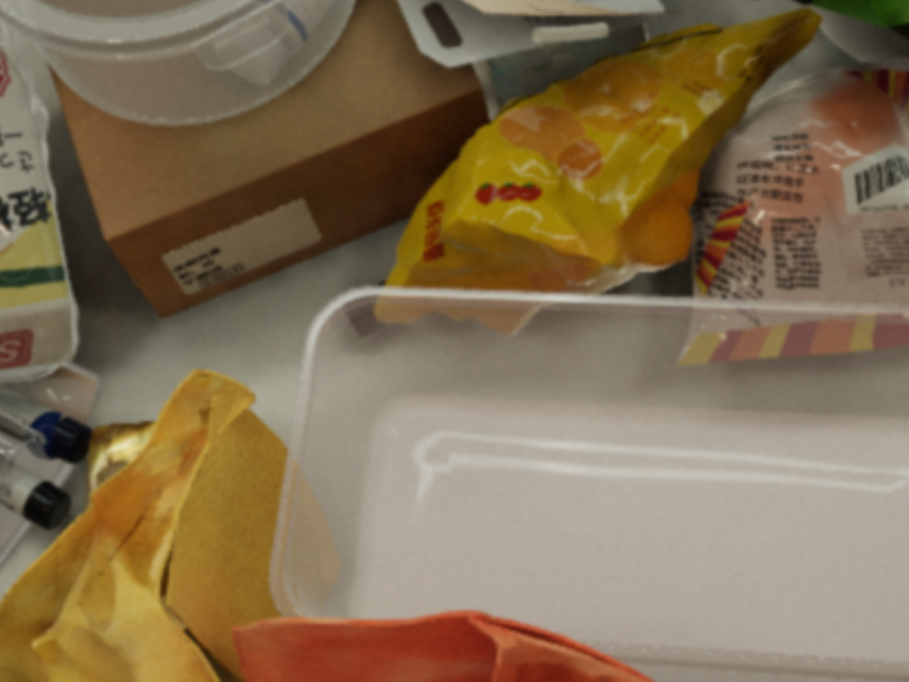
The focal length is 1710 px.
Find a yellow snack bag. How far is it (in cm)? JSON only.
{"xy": [582, 210], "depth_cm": 67.9}
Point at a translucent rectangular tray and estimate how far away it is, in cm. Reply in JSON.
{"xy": [771, 571], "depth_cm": 69.3}
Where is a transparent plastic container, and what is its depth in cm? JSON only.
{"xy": [150, 79], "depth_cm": 68.8}
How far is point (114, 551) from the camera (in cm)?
63.9
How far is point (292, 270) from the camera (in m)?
0.786
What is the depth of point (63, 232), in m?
0.810
